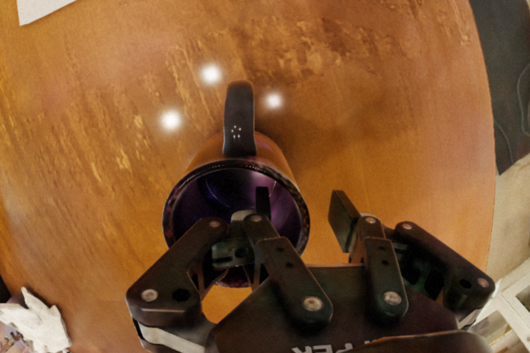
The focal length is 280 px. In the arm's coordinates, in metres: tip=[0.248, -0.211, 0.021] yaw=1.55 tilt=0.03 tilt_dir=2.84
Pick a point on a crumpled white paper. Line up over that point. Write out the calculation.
Crumpled white paper: at (46, 321)
Going straight down, the gripper lands at: (285, 167)
Gap right in the image ~ -0.318 m
Gap up in the image ~ -0.237 m
Image right, in the arm's axes = (cos(yaw), sin(yaw)) = (cos(1.55), sin(1.55)) = (0.021, 1.000)
Image up, in the arm's axes = (-sin(yaw), cos(yaw)) = (-1.000, 0.021)
Move = gap right * image right + gap up * image up = -0.318 * (0.021, 1.000) + (-0.237) * (-1.000, 0.021) = (0.230, -0.323) m
New position = tip + move = (0.248, -0.211) + (0.230, -0.323) = (0.478, -0.534) m
Length of the move = sqrt(0.230**2 + (-0.323)**2) = 0.397 m
Already lined up (within 0.02 m)? 0.397 >= 0.02, so no
